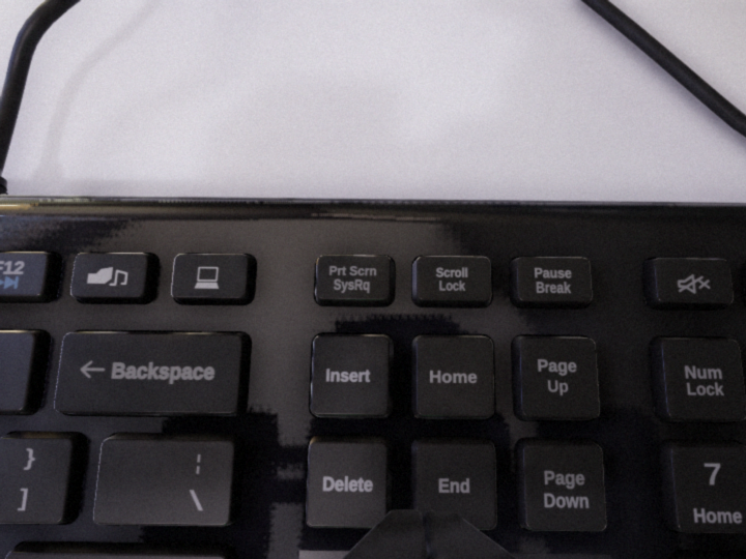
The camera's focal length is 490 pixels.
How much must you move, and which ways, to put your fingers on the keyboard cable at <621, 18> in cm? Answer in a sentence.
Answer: Go 5.9 centimeters right, 10.7 centimeters up and 7.4 centimeters forward.
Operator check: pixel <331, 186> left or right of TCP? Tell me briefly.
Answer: Confirmed: left.
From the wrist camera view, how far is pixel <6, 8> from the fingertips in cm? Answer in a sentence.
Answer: I estimate 18.1 centimeters.
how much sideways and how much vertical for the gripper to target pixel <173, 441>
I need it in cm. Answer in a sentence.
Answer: That's 4.2 centimeters left and 0.8 centimeters up.
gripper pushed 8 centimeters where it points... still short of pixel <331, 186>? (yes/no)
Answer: No.
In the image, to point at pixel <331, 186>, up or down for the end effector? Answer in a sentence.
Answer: That's a move up.
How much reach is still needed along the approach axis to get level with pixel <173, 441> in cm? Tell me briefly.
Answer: 2.1 centimeters more.
